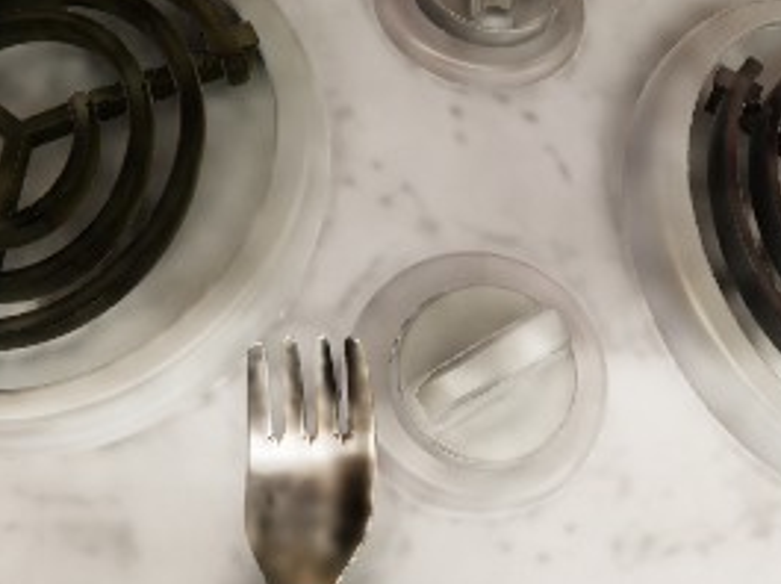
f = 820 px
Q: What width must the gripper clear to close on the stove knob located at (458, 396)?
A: Side to side, the width of the stove knob located at (458, 396) is about 35 mm.
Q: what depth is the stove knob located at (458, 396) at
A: The stove knob located at (458, 396) sits 138 mm from the camera.
